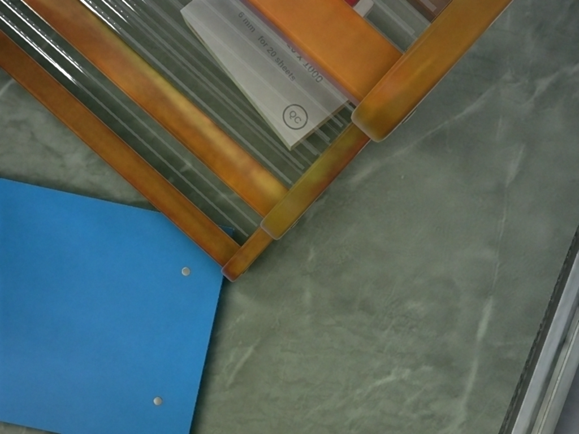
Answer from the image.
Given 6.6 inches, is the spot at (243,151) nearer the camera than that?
no
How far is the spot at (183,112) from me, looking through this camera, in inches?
12.8 inches
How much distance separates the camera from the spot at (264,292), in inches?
19.2 inches
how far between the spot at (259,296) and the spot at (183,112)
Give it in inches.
7.7 inches
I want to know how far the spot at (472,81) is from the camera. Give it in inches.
19.4 inches
